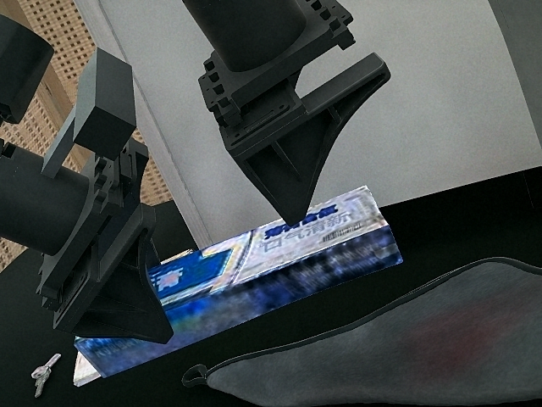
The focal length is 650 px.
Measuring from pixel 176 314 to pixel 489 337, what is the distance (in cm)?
21.8

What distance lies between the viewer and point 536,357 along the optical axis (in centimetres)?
40.5

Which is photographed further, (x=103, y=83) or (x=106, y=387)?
(x=106, y=387)

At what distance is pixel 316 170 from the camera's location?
399 millimetres

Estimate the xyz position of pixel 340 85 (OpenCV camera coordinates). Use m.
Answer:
(0.039, -0.066, 0.361)

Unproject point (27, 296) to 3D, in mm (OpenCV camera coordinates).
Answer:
(-368, 140, 976)

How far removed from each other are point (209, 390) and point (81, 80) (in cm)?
30.6

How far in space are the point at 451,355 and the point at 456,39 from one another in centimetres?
26.0

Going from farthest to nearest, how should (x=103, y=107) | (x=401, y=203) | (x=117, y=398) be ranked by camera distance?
(x=401, y=203) → (x=117, y=398) → (x=103, y=107)

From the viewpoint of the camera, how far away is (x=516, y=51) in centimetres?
13.9

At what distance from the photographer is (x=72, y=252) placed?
399mm

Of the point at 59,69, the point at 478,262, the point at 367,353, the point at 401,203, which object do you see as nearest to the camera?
the point at 367,353

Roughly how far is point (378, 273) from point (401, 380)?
0.194 metres

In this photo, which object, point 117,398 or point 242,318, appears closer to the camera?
point 242,318

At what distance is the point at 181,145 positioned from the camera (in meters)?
0.641

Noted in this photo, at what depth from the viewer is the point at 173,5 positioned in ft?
1.895

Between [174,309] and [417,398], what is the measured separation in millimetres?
177

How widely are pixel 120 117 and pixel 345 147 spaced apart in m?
0.296

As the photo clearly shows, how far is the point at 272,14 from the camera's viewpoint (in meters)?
0.361

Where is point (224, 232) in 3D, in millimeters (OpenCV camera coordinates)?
(-48, 31, 678)

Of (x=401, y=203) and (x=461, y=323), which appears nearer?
(x=461, y=323)

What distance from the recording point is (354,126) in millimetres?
594

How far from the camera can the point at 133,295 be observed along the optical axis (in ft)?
1.413
